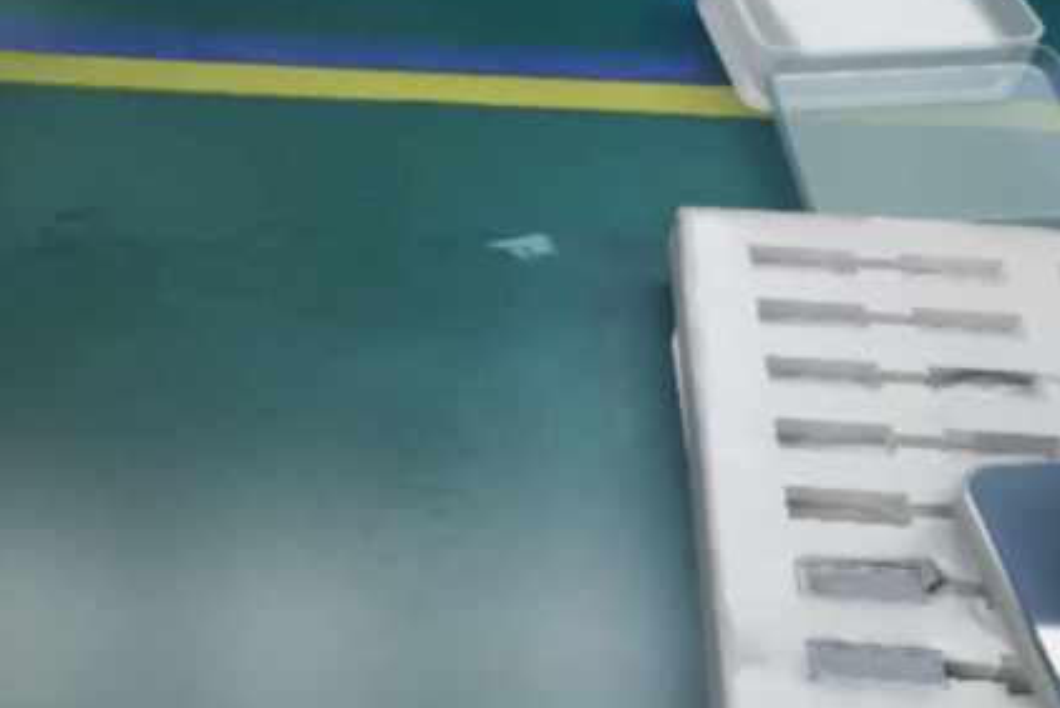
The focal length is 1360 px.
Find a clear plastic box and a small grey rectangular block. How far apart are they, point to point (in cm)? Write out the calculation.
Clear plastic box: pixel (995, 122), depth ≈ 38.9 cm
Small grey rectangular block: pixel (932, 676), depth ≈ 25.9 cm
Gap in the image plane ≈ 16.0 cm
Depth gap = 38.9 − 25.9 = 13.0 cm
Straight-line distance = √(gap in the image plane² + depth gap²) = √(16.0² + 13.0²) = 20.6 cm
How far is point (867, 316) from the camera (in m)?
0.324
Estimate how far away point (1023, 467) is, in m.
0.282
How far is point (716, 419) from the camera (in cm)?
29.9
